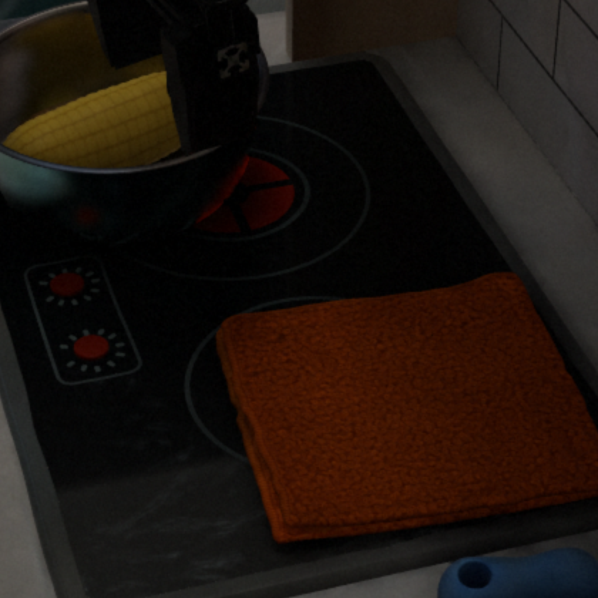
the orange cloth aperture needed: 4 inches
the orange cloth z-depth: 25 inches
